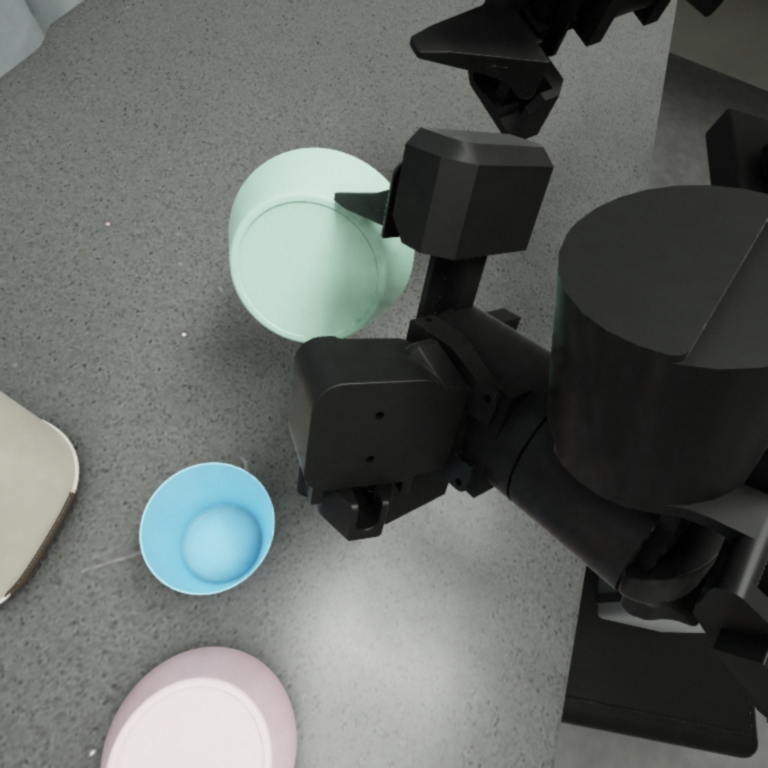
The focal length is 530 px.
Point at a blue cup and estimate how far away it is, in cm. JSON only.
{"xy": [207, 550], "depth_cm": 37.3}
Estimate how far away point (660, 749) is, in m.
1.10
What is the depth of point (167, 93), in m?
0.54
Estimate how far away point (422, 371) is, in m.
0.18
